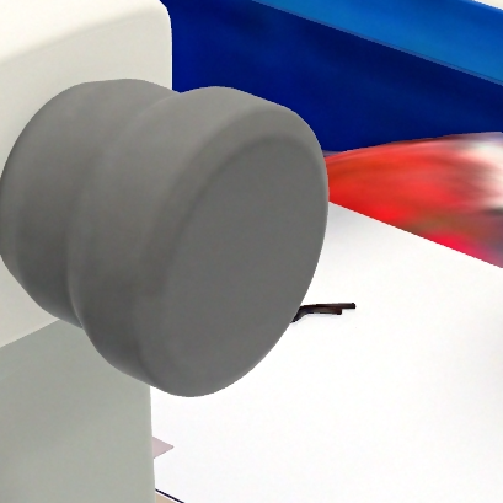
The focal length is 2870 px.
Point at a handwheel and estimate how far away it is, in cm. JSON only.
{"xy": [193, 231], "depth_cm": 82.3}
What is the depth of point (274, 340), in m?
0.873
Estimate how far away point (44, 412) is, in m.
0.925
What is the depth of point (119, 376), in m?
0.951
